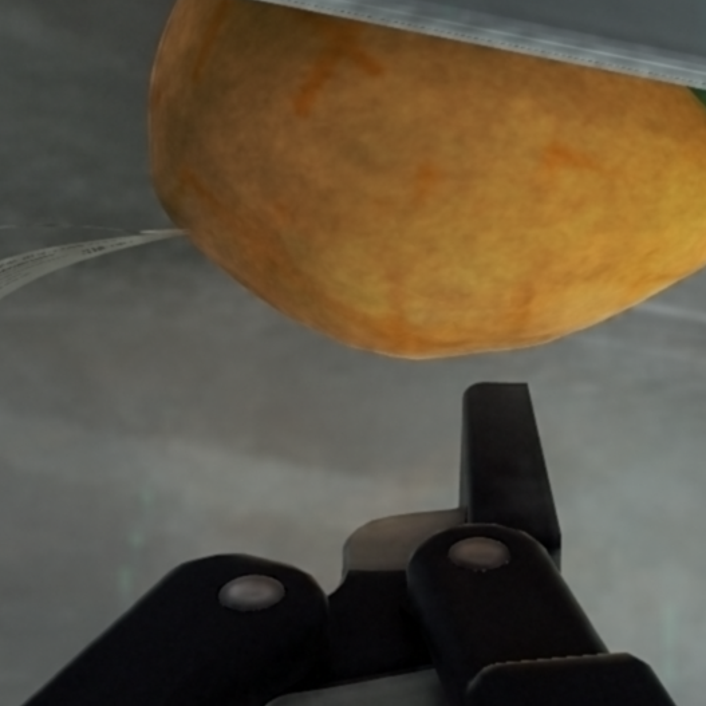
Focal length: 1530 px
[request] Checking: how far is the spot at <332, 311> from my camera right now in inches? Leave out the unit.
[reply] 9.3
[request] Quick one: depth of the spot at <259, 273> in inches? Leave out the unit.
[reply] 9.4
[request] Say whether the spot at <34, 52> is located less than 8 inches from the camera that shot this. (Y/N)
[reply] N
[request] Is the spot at <52, 164> further back in the scene than the spot at <659, 268>? (Y/N)
[reply] Y
[request] distance from camera to the spot at <393, 133> in inches? Leave out the unit.
[reply] 8.5
[request] How far is the spot at <34, 52> to the spot at <332, 311> in inches? Leave out the unit.
[reply] 4.1
